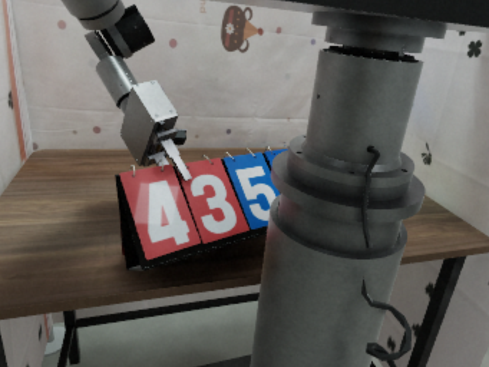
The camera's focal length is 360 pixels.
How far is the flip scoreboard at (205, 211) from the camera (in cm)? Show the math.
True span ≈ 15.2 cm
Opposite edges: (200, 160), (210, 250)
Span in the image = √((210 - 200)² + (250 - 160)²) = 91 px
Distance from the camera = focal length × true span / span in the image = 360 × 15.2 / 91 = 60.1 cm
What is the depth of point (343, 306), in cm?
36.8
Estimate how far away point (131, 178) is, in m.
0.535
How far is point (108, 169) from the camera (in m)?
0.893
